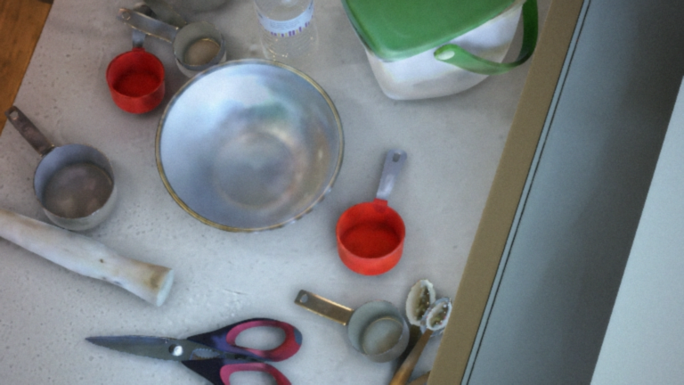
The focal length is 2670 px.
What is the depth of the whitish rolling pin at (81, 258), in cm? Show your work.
True size: about 3.9 cm
Opposite edges: (76, 272), (89, 238)
Size in pixels = sqrt((89 - 76)^2 + (272 - 238)^2) = 36 px
Depth = focal length * true size / size in pixels = 2670 * 3.9 / 36 = 289.2 cm
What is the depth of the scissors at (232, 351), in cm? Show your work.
True size: about 18.4 cm
Opposite edges: (120, 351), (297, 351)
Size in pixels = 297 - 120 = 177 px
Depth = focal length * true size / size in pixels = 2670 * 18.4 / 177 = 277.6 cm
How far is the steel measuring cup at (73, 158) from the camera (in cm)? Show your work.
True size: about 7.2 cm
Opposite edges: (34, 173), (98, 149)
Size in pixels = sqrt((98 - 34)^2 + (173 - 149)^2) = 68 px
Depth = focal length * true size / size in pixels = 2670 * 7.2 / 68 = 282.7 cm
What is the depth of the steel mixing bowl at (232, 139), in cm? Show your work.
True size: about 19.8 cm
Opposite edges: (154, 145), (344, 145)
Size in pixels = 344 - 154 = 190 px
Depth = focal length * true size / size in pixels = 2670 * 19.8 / 190 = 278.2 cm
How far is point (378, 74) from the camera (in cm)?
279.4
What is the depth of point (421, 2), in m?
2.665
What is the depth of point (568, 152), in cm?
164.1
